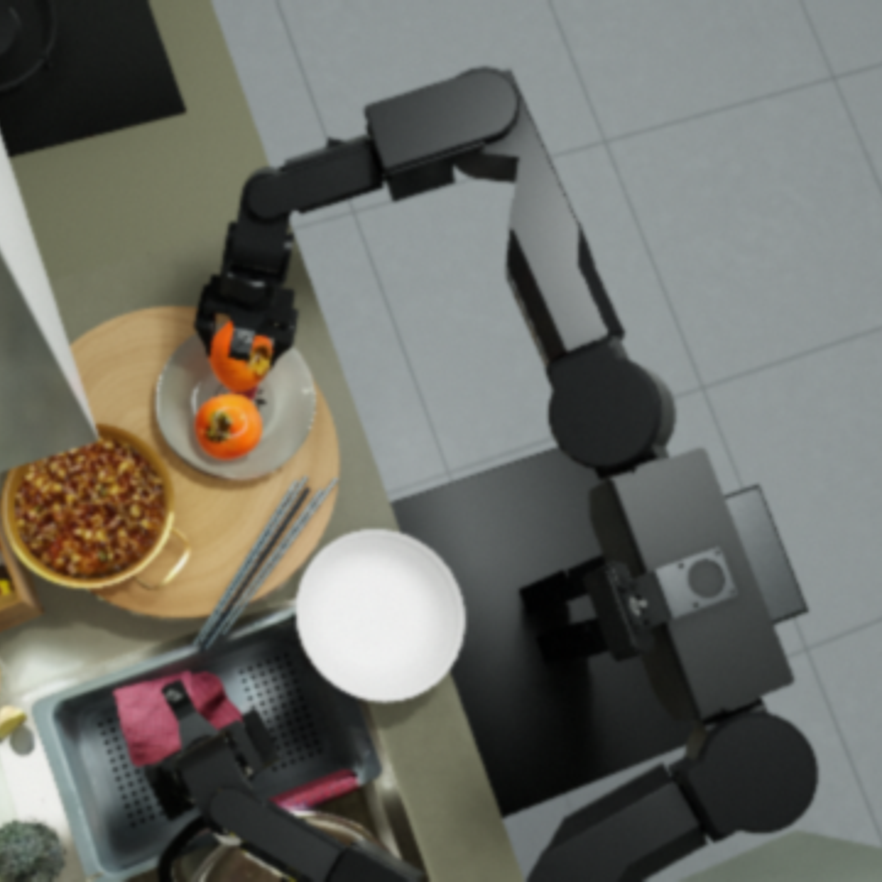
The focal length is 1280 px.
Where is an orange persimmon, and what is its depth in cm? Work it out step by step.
Position in the image: (233, 432)
Edge pixels: (198, 441), (258, 411)
Size in pixels = √((258 - 198)² + (441 - 411)²) = 67 px
Real size ≈ 8.1 cm
Depth = focal length × real size / size in pixels = 1280 × 8.1 / 67 = 154.7 cm
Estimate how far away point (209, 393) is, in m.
1.61
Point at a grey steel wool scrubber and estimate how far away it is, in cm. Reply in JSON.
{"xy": [23, 858], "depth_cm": 149.6}
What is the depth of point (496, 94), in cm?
139.3
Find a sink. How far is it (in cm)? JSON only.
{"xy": [40, 790], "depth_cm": 155.6}
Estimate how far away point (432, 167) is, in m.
1.41
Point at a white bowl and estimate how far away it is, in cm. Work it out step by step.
Position in the image: (400, 621)
Edge pixels: (380, 529), (380, 700)
Size in pixels = 700 - 529 = 171 px
Real size ≈ 21.3 cm
Depth = focal length × real size / size in pixels = 1280 × 21.3 / 171 = 159.4 cm
